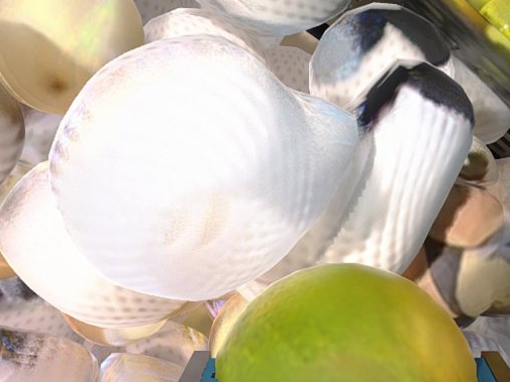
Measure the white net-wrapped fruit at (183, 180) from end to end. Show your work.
True size: about 9.2 cm
Edge pixels: (119, 286), (258, 59)
Size in pixels = sqrt((258 - 119)^2 + (286 - 59)^2) = 266 px
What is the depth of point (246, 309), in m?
0.122
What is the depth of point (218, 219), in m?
0.186
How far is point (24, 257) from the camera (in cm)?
26.0
